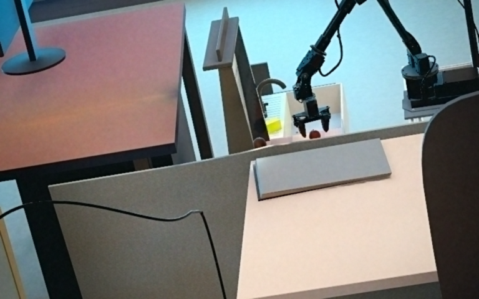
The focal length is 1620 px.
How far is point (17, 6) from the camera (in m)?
4.816
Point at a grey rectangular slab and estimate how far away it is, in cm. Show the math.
Pixel: (266, 169)
Edge pixels: (255, 180), (385, 154)
Apparent size = √((385 - 255)² + (180 - 154)²) = 133 px
Physical size ≈ 30.9 cm
Depth = focal length × physical size / apparent size = 1620 × 30.9 / 133 = 376.4 cm
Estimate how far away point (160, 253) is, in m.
4.096
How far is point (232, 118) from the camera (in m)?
4.060
